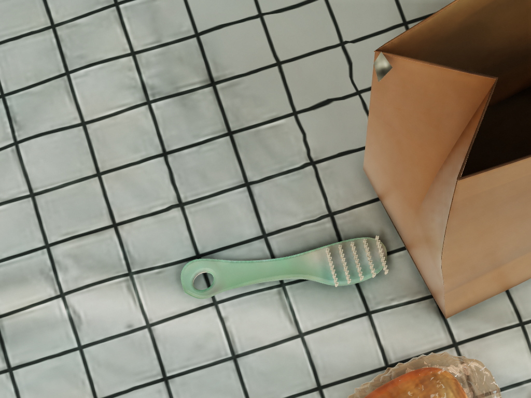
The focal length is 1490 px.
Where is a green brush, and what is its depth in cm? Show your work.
Location: (334, 270)
Endpoints: (182, 284), (386, 257)
Apparent span = sqrt((386 - 182)**2 + (284 - 257)**2) = 206 px
Physical span ~ 14.2 cm
Distance from the camera = focal length * physical span / apparent span = 1490 * 14.2 / 206 = 102.7 cm
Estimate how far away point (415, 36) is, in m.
0.806
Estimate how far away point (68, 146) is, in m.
1.051
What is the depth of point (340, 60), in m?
1.069
